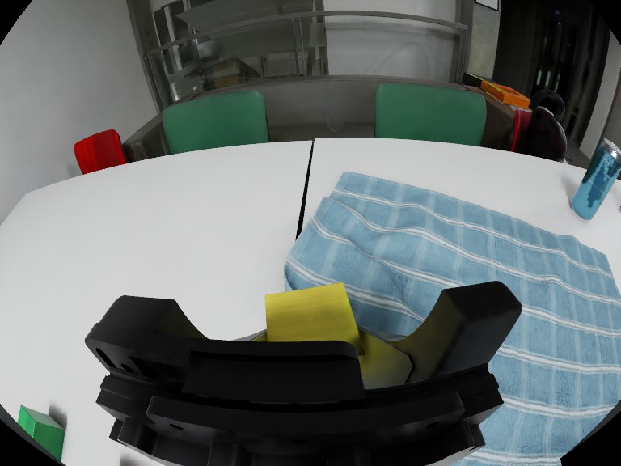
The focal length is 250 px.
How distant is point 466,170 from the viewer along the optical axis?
1.324 ft

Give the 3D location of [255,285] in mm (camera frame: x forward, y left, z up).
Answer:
(273, 62, -60)

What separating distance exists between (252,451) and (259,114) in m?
0.940

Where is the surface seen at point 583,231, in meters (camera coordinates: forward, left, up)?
(0.270, -0.519, 0.002)

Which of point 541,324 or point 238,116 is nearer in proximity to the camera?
point 541,324

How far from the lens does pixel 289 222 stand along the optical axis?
0.340 m

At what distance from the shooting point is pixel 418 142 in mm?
481

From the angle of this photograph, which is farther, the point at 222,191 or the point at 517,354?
the point at 222,191

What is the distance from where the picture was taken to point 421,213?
31.4 centimetres

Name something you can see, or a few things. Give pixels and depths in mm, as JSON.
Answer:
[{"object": "blue can", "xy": [585, 200], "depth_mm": 268}, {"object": "orange box", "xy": [495, 89], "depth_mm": 1099}]

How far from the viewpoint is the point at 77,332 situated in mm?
224

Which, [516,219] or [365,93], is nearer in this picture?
[516,219]

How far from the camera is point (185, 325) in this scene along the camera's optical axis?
0.054m

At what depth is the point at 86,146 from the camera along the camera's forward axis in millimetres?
893

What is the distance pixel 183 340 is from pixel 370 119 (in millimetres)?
1536

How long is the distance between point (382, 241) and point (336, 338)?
0.189 metres

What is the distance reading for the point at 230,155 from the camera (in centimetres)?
49.5

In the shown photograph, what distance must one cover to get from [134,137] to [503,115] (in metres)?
1.925
